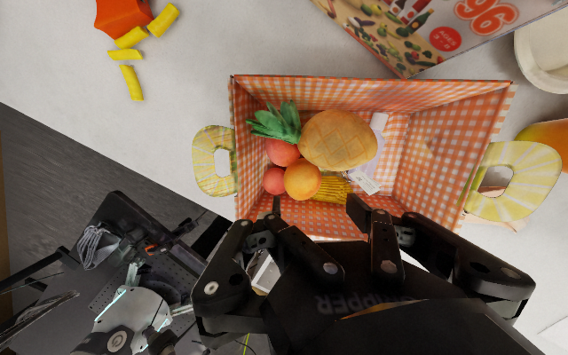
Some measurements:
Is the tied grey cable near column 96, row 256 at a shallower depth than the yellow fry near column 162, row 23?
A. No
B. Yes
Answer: A.
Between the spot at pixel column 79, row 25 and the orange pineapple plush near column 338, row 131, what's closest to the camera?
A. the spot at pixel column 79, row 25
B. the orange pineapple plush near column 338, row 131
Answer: B.
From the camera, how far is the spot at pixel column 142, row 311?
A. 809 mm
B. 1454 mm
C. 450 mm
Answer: C.
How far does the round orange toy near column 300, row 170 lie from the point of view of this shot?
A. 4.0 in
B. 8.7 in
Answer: B.
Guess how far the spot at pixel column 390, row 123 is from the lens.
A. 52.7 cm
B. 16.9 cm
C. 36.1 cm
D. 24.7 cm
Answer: D.
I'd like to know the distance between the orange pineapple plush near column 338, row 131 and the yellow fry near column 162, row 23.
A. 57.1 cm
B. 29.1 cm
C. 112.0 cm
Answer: B.
